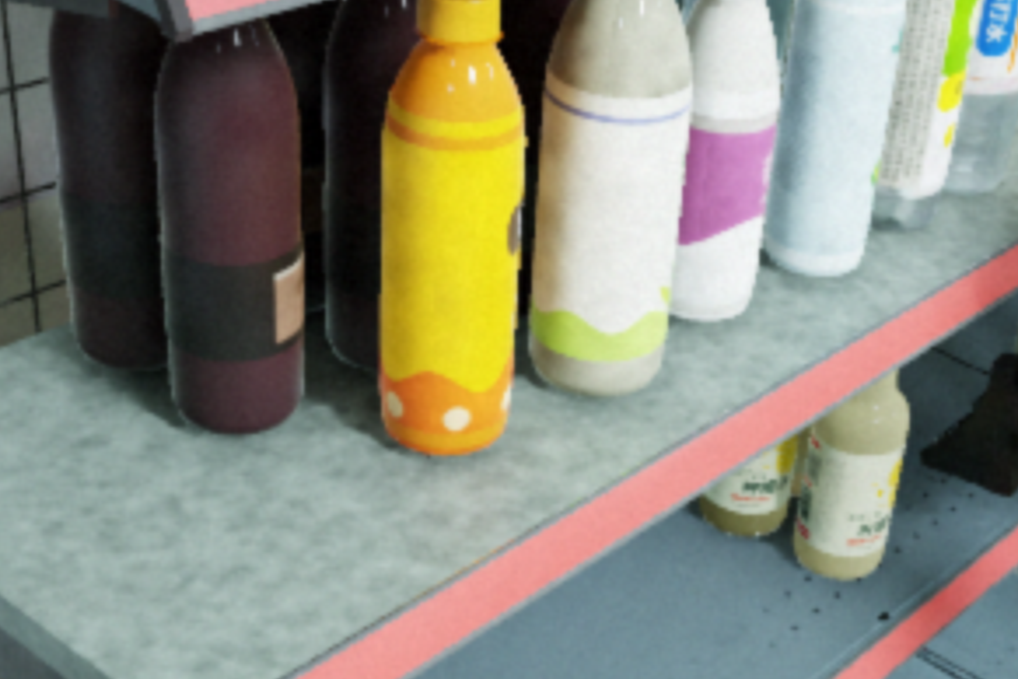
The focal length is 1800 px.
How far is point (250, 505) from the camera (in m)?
0.800
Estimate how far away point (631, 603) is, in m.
1.211
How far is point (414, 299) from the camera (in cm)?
79.7
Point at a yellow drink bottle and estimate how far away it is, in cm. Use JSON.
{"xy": [460, 407], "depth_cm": 82.8}
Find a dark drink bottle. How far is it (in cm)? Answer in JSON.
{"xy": [243, 145], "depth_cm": 75.7}
